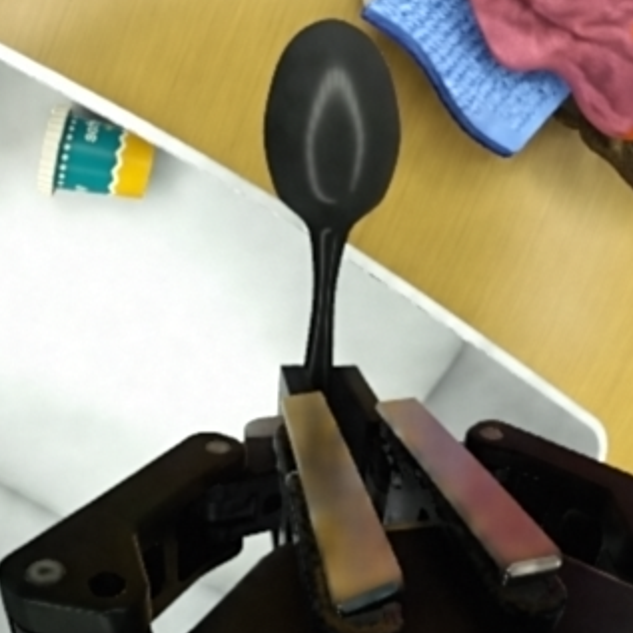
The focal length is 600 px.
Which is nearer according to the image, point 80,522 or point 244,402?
point 80,522

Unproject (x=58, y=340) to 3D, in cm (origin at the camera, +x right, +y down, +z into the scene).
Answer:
(-16.0, 1.6, 34.8)

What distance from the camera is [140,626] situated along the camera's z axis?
0.075 metres

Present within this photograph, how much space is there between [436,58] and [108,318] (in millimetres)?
242

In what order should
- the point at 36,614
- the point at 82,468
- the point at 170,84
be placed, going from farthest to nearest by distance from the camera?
the point at 82,468
the point at 170,84
the point at 36,614

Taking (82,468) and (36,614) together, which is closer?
(36,614)

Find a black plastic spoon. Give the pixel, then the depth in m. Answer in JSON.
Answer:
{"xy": [308, 134], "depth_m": 0.140}

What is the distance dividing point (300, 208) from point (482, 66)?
0.640 feet

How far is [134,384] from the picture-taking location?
36.5 cm

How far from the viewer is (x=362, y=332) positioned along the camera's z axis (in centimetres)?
37.8

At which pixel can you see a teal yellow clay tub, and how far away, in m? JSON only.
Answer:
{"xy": [114, 160], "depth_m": 0.284}

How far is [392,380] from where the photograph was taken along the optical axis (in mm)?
393

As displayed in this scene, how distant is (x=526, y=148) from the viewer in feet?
1.189

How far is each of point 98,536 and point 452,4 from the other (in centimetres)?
30.0

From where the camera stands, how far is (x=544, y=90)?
0.289 m

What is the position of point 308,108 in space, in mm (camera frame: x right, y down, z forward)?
(-1, -50, 139)

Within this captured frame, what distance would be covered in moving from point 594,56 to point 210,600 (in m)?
0.427

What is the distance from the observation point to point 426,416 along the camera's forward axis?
11.9cm

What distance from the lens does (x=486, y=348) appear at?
0.716 feet
